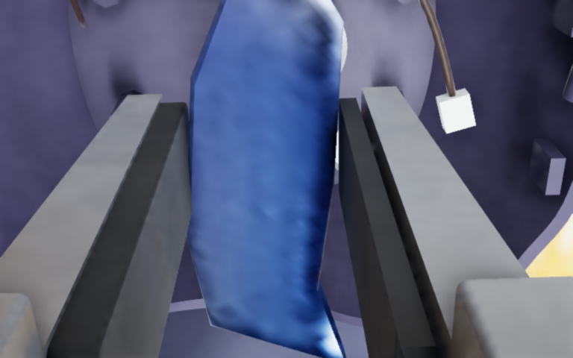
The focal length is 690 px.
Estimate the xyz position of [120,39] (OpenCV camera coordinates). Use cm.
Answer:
(-3.1, -2.6, 13.0)

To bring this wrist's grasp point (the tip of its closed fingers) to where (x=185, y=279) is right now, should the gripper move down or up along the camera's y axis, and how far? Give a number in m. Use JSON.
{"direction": "down", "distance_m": 0.023}

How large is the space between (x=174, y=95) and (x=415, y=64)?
47 millimetres

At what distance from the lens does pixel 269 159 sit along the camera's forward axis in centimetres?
7.8

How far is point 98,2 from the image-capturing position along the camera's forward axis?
0.115m

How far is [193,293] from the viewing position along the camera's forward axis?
4.96 inches

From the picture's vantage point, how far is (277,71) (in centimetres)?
7.4

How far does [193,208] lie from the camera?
0.081m

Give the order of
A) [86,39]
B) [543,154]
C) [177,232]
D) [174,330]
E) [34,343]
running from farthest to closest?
[174,330] > [86,39] > [543,154] > [177,232] > [34,343]

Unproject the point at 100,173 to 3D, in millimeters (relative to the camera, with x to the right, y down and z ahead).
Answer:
(-16, -1, 61)

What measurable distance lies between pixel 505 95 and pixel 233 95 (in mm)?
62

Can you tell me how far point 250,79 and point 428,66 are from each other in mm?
67

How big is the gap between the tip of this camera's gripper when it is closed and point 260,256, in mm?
13

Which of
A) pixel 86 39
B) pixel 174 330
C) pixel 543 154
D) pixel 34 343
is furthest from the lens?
pixel 174 330

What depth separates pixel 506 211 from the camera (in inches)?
4.55

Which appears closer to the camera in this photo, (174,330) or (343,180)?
(343,180)

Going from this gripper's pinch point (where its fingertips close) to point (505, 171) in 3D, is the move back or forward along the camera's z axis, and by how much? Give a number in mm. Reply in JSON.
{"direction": "forward", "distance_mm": 36}

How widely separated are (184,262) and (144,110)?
61mm

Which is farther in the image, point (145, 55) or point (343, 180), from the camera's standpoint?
point (145, 55)

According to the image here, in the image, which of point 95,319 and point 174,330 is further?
point 174,330

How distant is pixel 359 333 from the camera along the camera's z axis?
0.165 m

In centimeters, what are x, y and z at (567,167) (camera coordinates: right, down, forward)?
(4.2, -0.2, 10.4)

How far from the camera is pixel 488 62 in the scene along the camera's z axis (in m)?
0.122

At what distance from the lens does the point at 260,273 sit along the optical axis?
8.5 cm

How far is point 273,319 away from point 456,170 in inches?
2.24

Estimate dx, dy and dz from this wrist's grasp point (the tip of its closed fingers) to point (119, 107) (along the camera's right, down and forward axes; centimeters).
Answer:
(-1.6, -0.4, -0.6)

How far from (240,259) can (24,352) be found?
4.8 cm
